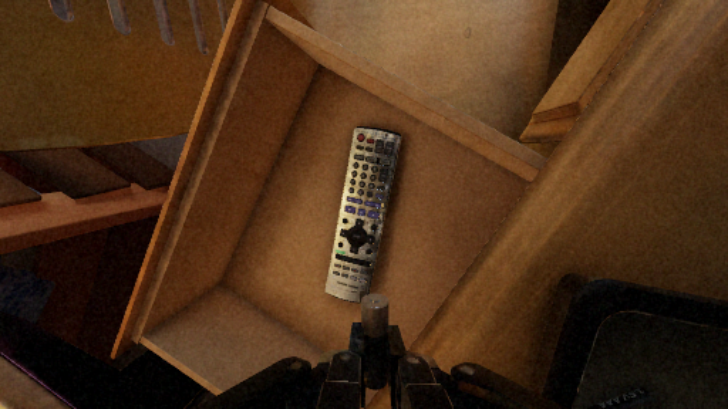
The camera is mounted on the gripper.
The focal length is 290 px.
**Question:** Tell which is farther away: the point at (x=523, y=321) or the point at (x=120, y=105). Reply in plain English.
**Answer:** Of the point at (x=523, y=321) and the point at (x=120, y=105), the one sitting further away is the point at (x=120, y=105).

**Question:** Measure the straight-line distance from the point at (x=159, y=237) to the grey remote control near (x=359, y=253). Round it. Reply in plain English.
**Answer:** distance from the point at (x=159, y=237) to the grey remote control near (x=359, y=253) is roughly 7 inches

**Question:** How far back from the lens is the grey remote control near (x=359, y=253)? Round it. Reply in plain English.
**Answer:** Relative to the camera, the grey remote control near (x=359, y=253) sits at a depth of 13 inches.

**Question:** which is deeper the point at (x=144, y=225) or the point at (x=651, y=306)
Reply in plain English.
**Answer:** Of the point at (x=144, y=225) and the point at (x=651, y=306), the camera is farther from the point at (x=144, y=225).

**Question:** What is the distance between the camera and the point at (x=501, y=399)? Round it. Reply in plain English.
**Answer:** Looking through the camera, the point at (x=501, y=399) is about 4 inches away.

**Question:** By how much does the camera's distance to the point at (x=157, y=41) exceed its distance to the point at (x=159, y=237)? Round it. Reply in plain English.
**Answer:** Taking the point at (x=159, y=237) as the reference, the point at (x=157, y=41) is farther away by 2 inches.

